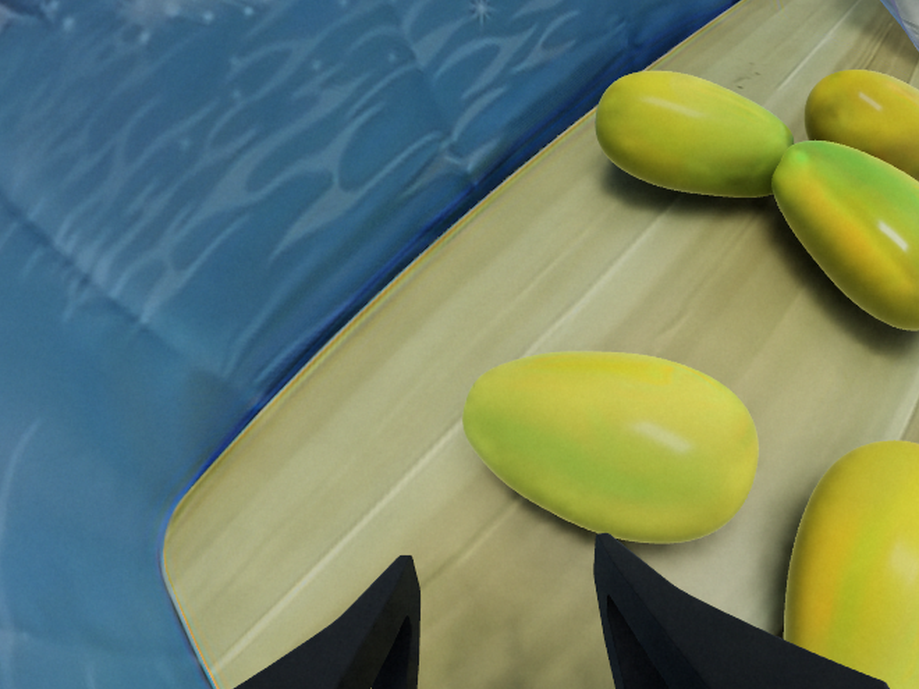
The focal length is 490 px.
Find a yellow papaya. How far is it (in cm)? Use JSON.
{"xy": [682, 430], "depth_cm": 13.7}
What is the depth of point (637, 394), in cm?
14.7
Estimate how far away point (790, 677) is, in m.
0.041
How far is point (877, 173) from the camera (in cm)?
16.3
